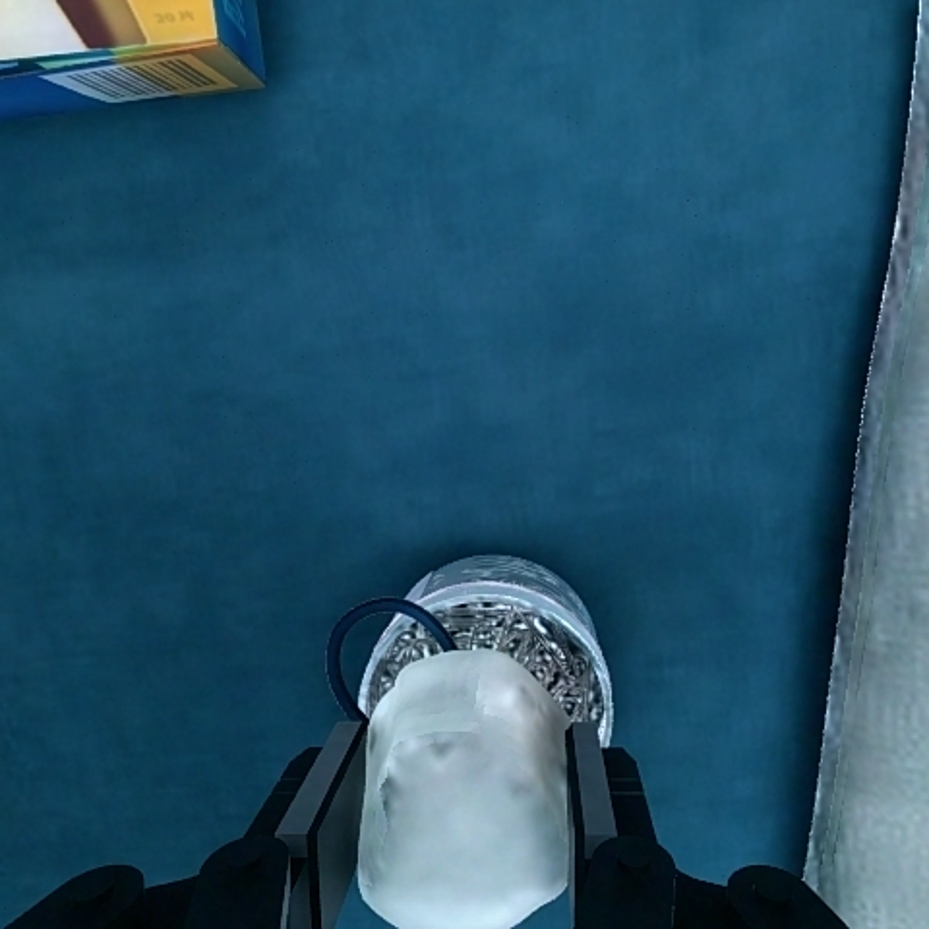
If the jaws kept going straight ahead, would they pass within 2 in of the round tub located at [488, 587]? Answer yes or no.
=> yes
What advance is still needed to bring the fingertips level with the round tub located at [488, 587]? Report lengths in inches. Leave out the unit.
=> 0.9
